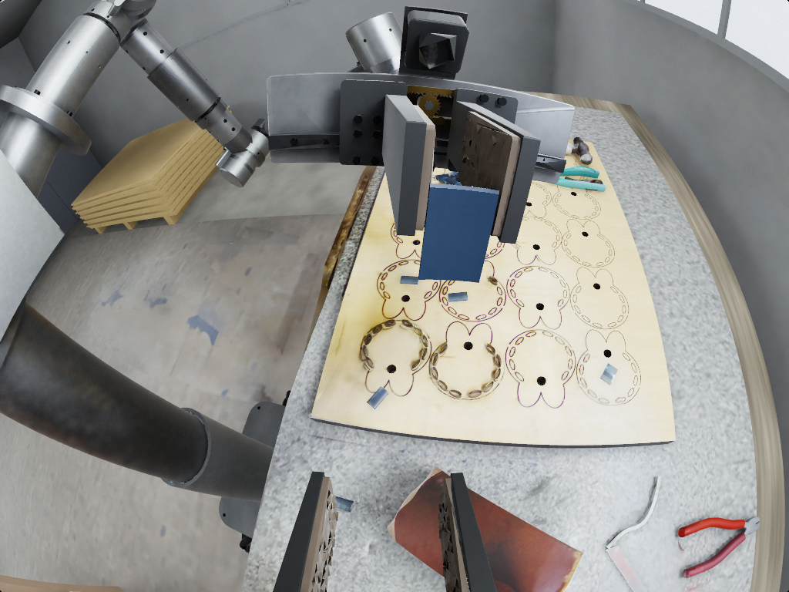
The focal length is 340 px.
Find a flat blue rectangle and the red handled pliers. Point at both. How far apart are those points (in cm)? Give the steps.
Flat blue rectangle: at (473, 213), depth ≈ 7.4 cm
Red handled pliers: at (687, 530), depth ≈ 19.7 cm
Difference in the image plane ≈ 39.2 cm
Depth difference = 19.7 - 7.4 = 12.3 cm
Distance = √(difference in the image plane² + depth difference²) = √(39.2² + 12.3²) = 41.1 cm
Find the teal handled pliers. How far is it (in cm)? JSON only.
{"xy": [575, 183], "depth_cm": 48.7}
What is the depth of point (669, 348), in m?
0.333
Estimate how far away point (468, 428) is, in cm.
31.8
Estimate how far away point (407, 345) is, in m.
0.384
